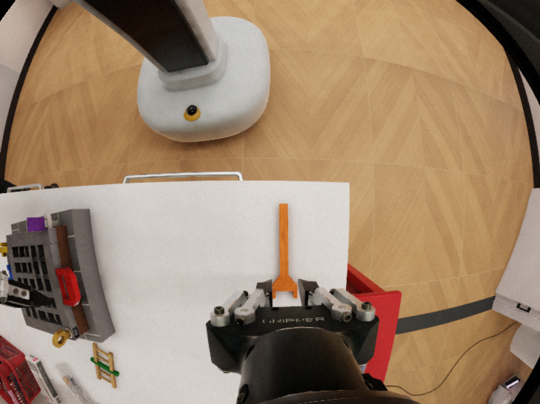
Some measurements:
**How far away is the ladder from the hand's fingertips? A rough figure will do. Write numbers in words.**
Thirty-four centimetres.

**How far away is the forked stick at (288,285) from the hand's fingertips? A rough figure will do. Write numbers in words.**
Four centimetres.

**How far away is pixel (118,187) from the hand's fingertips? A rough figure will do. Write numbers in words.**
Twenty-five centimetres.

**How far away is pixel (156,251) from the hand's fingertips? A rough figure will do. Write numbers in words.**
Seventeen centimetres.

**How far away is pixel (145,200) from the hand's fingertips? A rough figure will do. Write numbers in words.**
Twenty centimetres.

